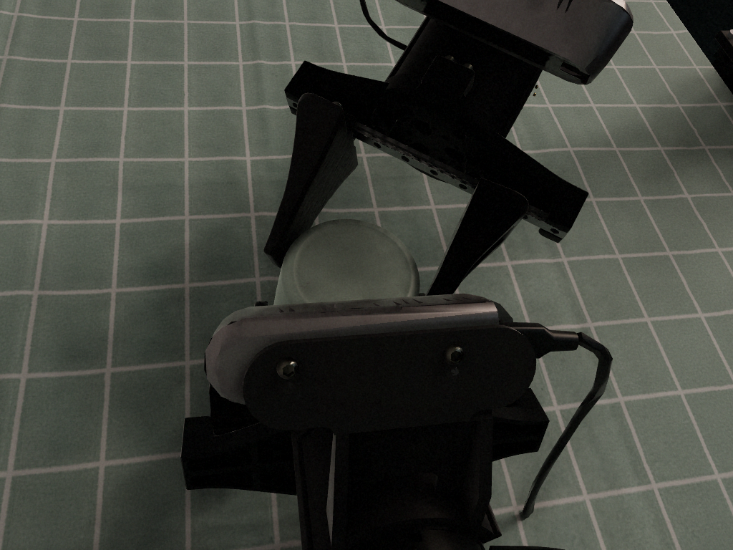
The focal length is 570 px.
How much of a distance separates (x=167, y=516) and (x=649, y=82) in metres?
0.482

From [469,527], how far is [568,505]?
5.51 inches

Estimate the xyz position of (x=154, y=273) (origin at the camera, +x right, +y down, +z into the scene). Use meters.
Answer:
(-0.121, -0.001, 0.327)

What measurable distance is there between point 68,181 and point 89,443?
0.164m

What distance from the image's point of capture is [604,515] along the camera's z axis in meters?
0.290

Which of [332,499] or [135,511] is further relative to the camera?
[135,511]

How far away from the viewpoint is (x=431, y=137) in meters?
0.264

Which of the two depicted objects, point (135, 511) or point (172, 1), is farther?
point (172, 1)

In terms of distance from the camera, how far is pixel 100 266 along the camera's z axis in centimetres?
32.4

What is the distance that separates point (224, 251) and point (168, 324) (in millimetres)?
55

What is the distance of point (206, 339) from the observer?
31.1cm

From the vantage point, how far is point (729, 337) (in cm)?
35.9

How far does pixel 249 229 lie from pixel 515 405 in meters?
0.191

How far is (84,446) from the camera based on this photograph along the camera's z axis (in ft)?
0.898

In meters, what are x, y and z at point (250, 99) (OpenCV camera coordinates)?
(-0.082, -0.125, 0.409)

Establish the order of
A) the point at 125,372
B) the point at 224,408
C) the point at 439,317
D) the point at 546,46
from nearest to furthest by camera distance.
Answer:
the point at 439,317
the point at 546,46
the point at 224,408
the point at 125,372

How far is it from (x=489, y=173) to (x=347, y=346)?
13.9 centimetres

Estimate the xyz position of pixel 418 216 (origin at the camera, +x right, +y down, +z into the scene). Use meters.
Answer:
(0.034, -0.038, 0.375)

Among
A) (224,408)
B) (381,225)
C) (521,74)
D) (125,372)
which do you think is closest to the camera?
(224,408)

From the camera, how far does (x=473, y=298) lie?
0.547 feet

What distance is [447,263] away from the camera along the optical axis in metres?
0.238

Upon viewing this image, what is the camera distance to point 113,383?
0.291 m
